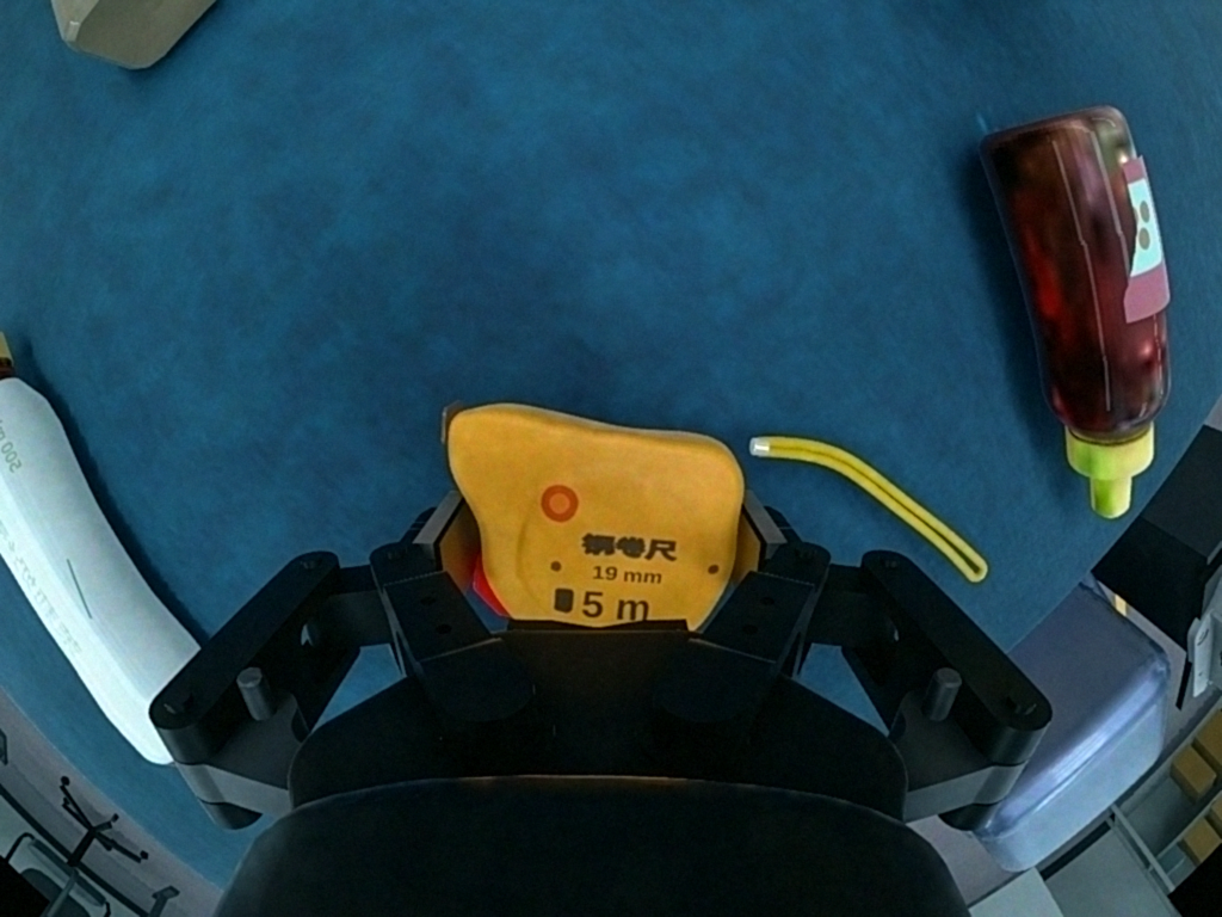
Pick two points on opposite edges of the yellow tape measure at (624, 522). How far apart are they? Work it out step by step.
True size ≈ 6.8 cm
Endpoints: (470, 506), (736, 535)
Apparent size = √((736 − 470)² + (535 − 506)²) = 268 px
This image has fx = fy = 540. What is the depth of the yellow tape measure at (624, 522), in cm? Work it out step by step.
Depth = focal length × true size ÷ apparent size = 540 × 6.8 ÷ 268 = 13.7 cm
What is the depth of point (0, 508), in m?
0.12
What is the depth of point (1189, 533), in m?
0.25
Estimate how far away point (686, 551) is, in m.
0.13
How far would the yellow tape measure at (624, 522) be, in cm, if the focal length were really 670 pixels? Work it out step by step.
Depth = focal length × true size ÷ apparent size = 670 × 6.8 ÷ 268 = 17.0 cm
